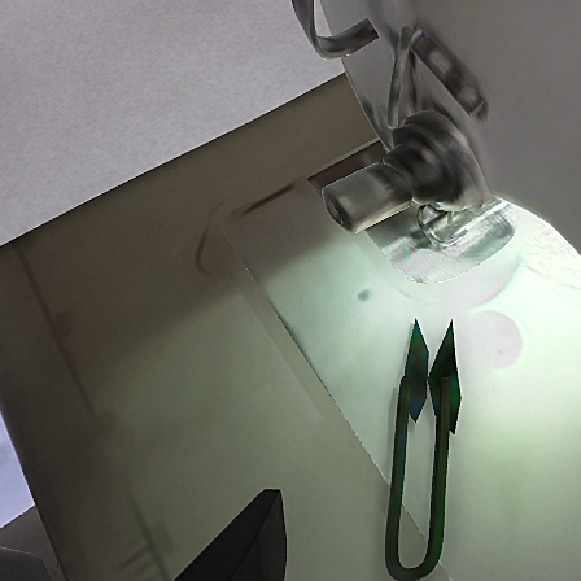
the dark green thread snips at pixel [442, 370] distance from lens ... 25 centimeters.
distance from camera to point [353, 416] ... 26 centimeters.
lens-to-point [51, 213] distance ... 32 centimeters.
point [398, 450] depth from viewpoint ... 24 centimeters.
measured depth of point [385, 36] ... 16 centimeters.
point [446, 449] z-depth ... 23 centimeters.
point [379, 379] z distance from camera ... 26 centimeters.
